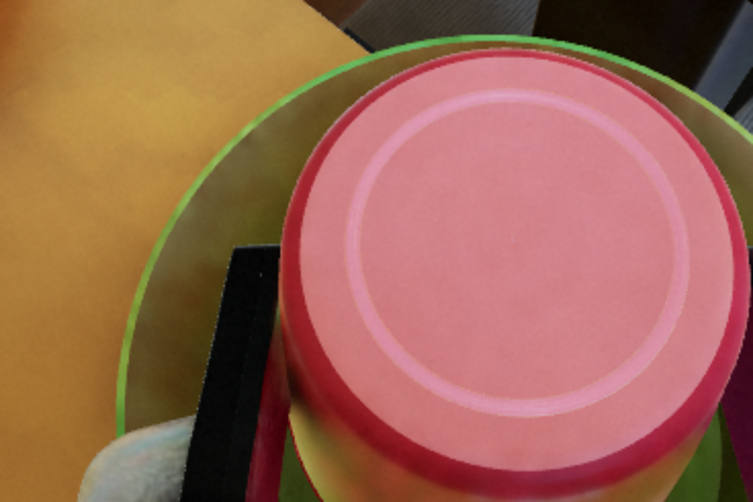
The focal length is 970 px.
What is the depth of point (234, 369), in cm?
11.5
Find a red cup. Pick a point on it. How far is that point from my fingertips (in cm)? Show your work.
Where the fingertips would meet: at (501, 263), depth ≈ 14.1 cm
Red cup: at (535, 207), depth ≈ 11.2 cm
Forward = object depth − fingertip depth = 11.2 − 14.1 = -2.9 cm
Right of the fingertips ≈ 0.2 cm
Down from the fingertips ≈ -1.1 cm
Distance = √(forward² + right² + down²) = √((-2.9)² + 0.2² + (-1.1)²) = 3.1 cm
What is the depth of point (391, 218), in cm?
11.2
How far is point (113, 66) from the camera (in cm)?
22.9
